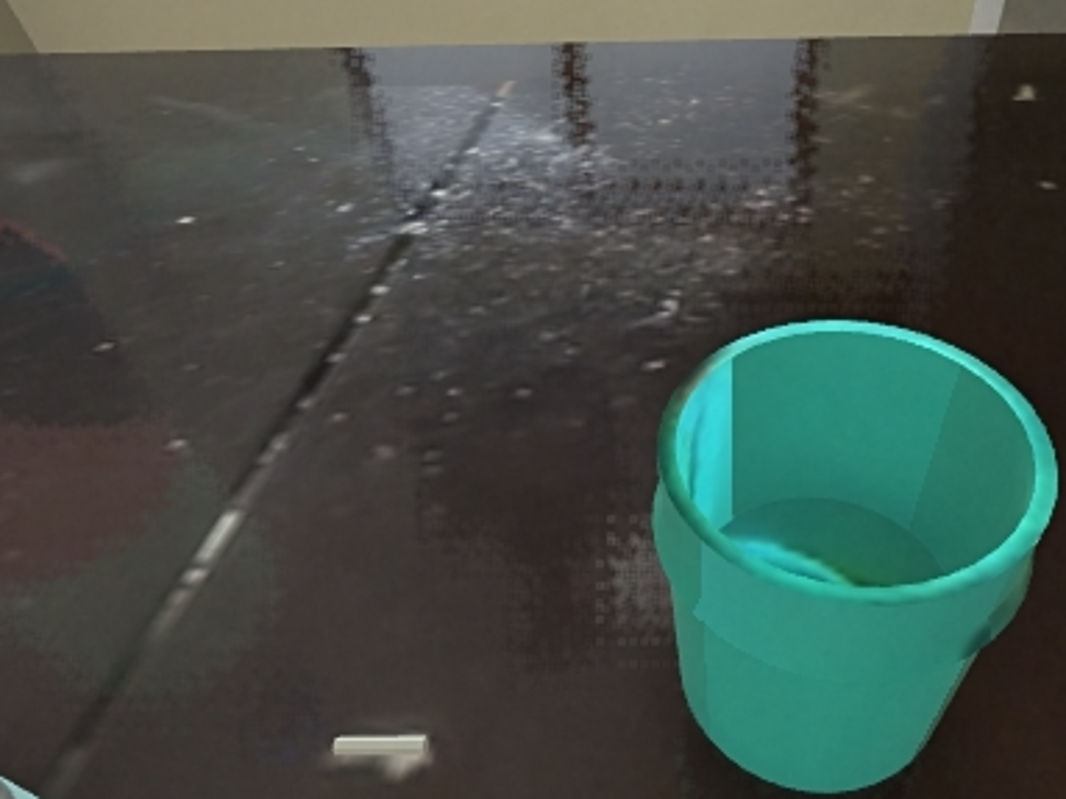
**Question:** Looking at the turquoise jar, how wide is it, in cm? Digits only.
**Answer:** 3.2

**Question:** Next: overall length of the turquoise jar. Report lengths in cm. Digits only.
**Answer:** 5.0

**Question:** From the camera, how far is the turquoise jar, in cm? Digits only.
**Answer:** 9.1

